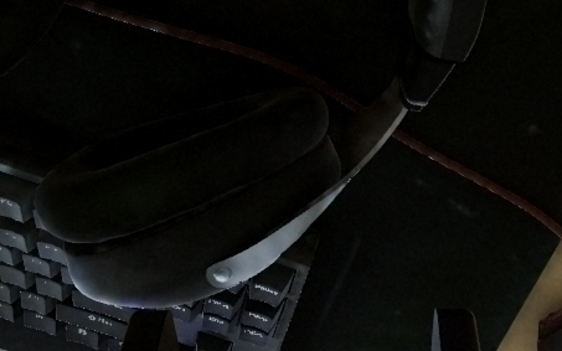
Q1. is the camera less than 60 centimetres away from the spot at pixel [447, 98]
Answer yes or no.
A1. yes

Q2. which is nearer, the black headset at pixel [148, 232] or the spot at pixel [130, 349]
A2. the spot at pixel [130, 349]

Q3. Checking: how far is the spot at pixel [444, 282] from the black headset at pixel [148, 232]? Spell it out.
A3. seventeen centimetres

